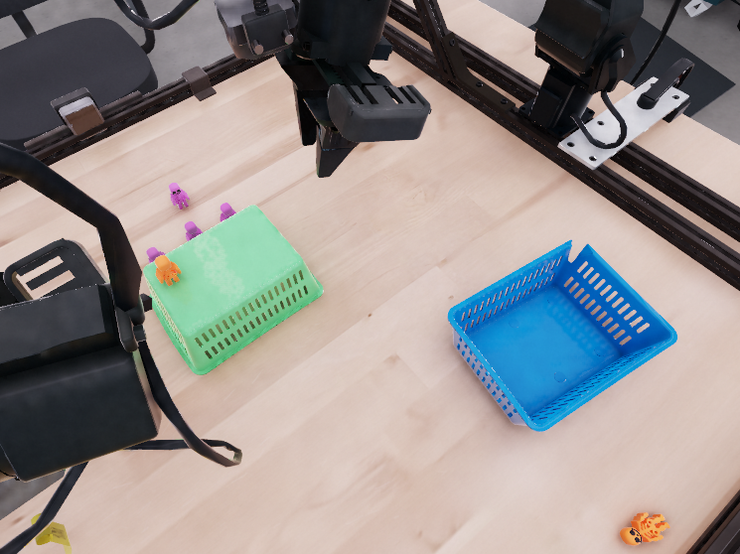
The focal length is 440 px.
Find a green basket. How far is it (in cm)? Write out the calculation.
Position in the image: (223, 261)
Edges: (163, 328), (289, 243)
Size in pixels = sqrt((289 - 163)^2 + (328 - 243)^2) = 152 px
Real size ≈ 15.6 cm
Depth = focal length * real size / size in pixels = 440 * 15.6 / 152 = 45.2 cm
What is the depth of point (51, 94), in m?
1.204
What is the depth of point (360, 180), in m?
0.533
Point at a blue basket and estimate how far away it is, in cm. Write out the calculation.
Position in the image: (545, 377)
Edges: (480, 381), (626, 282)
Size in pixels = sqrt((626 - 480)^2 + (381 - 282)^2) = 176 px
Real size ≈ 15.1 cm
Depth = focal length * real size / size in pixels = 440 * 15.1 / 176 = 37.8 cm
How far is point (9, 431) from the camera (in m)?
0.133
